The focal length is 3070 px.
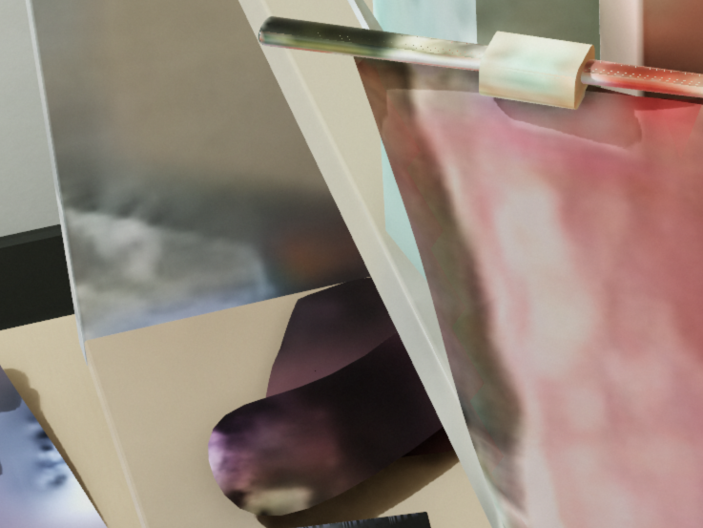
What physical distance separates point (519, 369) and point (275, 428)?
88.3 centimetres

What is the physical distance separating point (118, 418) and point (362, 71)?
0.960 metres

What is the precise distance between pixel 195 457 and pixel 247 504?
0.067 meters

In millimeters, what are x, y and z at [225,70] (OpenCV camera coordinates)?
(-56, -87, 1374)

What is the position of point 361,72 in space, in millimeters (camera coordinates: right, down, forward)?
(1, -28, 442)

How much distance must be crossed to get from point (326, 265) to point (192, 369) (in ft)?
0.285

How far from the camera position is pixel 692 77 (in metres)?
0.421

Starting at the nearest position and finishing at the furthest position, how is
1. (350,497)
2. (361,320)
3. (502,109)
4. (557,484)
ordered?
(502,109), (557,484), (350,497), (361,320)

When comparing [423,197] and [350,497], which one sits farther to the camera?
[350,497]

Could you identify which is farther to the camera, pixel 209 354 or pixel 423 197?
pixel 209 354

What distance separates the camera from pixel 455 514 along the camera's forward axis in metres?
1.323

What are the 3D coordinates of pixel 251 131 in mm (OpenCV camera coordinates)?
(-46, -60, 1397)

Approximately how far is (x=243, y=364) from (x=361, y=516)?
0.398 feet

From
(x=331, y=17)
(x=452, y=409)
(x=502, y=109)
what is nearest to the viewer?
(x=502, y=109)

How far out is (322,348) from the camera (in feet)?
4.620

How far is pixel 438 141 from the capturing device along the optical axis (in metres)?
0.441

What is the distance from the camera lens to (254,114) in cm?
139.2

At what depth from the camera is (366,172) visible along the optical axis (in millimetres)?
712

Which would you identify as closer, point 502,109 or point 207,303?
point 502,109

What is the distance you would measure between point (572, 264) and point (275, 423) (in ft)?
2.971

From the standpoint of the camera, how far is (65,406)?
1427 mm

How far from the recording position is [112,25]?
134.5 cm

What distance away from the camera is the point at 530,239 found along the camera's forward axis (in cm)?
44.7
